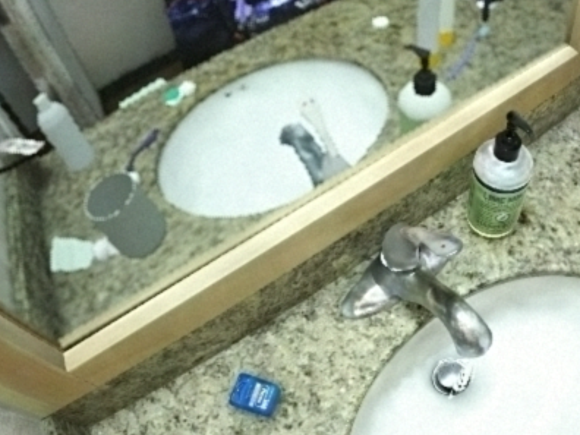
distance from the faucet handle located at <404, 254> to the green soap bottle located at <500, 195> is roughly 4.9 inches
Out of the tap located at <374, 281> and the faucet handle located at <404, 254>, closest to the camera is the faucet handle.
Measured from the camera, the green soap bottle located at <500, 195> is 17.2 inches away.
In camera coordinates, the surface at <424, 46> has a depth of 14.2 inches.
From where the picture was taken, the surface at <539, 114> is about 21.1 inches away.
Relative to the camera, the surface at <516, 81> sits at a depth of 18.3 inches.
The camera is separated from the surface at <158, 226> by 14.0 inches.
Measured in 3D, the distance from the surface at <79, 339> to the tap located at <374, 281> is 12.7 inches.
